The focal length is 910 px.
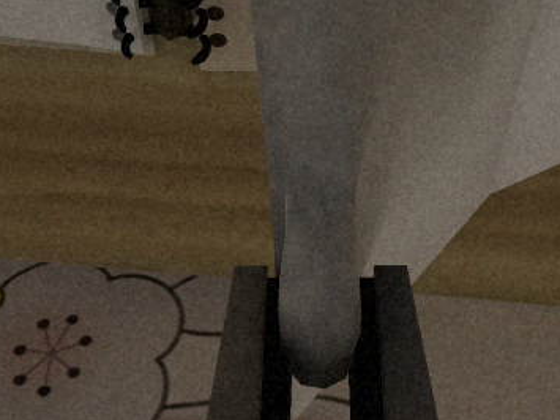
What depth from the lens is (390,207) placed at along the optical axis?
15.5cm

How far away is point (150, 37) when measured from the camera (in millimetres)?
267

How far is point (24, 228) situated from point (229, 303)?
0.852 feet

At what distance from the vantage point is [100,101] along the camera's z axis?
0.968 feet

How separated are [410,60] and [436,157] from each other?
0.045 meters

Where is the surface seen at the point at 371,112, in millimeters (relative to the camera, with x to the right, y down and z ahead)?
(11, -12, 111)

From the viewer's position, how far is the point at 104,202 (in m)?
0.338

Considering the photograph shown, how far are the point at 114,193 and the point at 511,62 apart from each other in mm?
187

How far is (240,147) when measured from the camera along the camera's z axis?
0.303 metres

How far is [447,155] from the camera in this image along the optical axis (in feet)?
0.584

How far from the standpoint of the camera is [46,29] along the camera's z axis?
265 millimetres

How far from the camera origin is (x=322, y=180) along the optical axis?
10.6 cm

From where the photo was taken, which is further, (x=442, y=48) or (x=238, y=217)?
(x=238, y=217)

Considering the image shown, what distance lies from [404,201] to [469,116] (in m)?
0.023

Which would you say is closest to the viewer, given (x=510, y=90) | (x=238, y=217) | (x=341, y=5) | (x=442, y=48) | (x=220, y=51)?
(x=341, y=5)

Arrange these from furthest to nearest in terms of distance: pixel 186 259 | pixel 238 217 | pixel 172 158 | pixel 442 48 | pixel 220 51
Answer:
pixel 186 259 → pixel 238 217 → pixel 172 158 → pixel 220 51 → pixel 442 48

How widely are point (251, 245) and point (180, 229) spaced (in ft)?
0.090

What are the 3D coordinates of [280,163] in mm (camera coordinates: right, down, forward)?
(0, -5, 105)

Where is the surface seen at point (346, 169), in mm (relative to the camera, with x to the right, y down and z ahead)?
(8, -5, 106)

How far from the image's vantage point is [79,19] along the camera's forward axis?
25.9 centimetres

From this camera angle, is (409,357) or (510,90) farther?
(510,90)

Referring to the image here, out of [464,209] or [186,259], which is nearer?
[464,209]

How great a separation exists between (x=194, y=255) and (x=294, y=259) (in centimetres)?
25.5
